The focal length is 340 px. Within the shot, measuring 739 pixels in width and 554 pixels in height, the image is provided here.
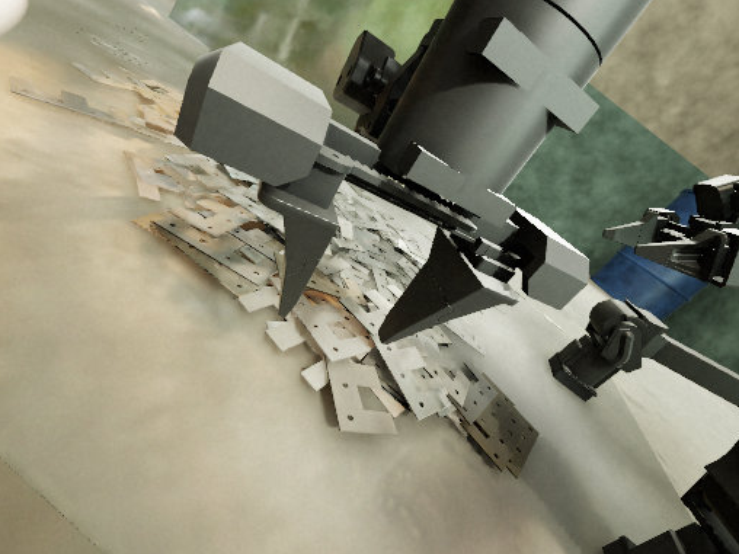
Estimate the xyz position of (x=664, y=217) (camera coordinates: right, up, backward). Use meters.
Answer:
(0.438, 0.088, -0.509)

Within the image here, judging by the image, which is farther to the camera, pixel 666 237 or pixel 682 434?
pixel 682 434

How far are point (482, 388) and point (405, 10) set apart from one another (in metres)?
1.110

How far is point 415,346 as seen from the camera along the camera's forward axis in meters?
0.336

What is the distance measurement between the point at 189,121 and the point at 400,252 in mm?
519

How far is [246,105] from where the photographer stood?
0.310ft

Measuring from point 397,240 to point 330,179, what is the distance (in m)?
0.510

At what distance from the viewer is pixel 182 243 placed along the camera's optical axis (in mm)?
289

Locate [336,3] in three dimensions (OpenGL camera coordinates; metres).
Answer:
(-0.104, 0.855, -1.071)

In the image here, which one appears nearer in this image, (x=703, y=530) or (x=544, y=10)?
(x=544, y=10)

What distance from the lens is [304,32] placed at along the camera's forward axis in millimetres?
1116

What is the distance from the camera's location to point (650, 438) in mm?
604

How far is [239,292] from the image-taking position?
27.8cm

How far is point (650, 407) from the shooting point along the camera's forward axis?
762 mm

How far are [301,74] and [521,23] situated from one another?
1.227 m

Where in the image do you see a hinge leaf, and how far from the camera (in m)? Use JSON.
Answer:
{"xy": [354, 307], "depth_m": 0.321}

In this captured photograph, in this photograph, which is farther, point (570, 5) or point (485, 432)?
point (485, 432)

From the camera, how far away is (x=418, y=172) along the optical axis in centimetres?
11.8
